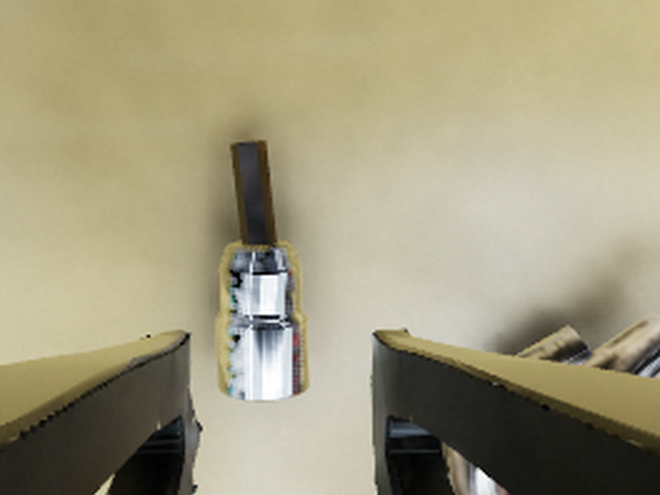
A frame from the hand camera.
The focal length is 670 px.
- estimated 3D distance, the point at x=208, y=88 to the point at x=366, y=448: 7.6 centimetres
- the point at x=66, y=68 depth: 10.9 centimetres
- closest between the silver socket at pixel x=271, y=353 and the point at x=543, y=401: The point at x=543, y=401
- true distance the point at x=543, y=401 to the silver socket at pixel x=271, y=353: 7.2 centimetres
- the point at x=66, y=68 / the point at x=568, y=101 distance: 8.7 centimetres
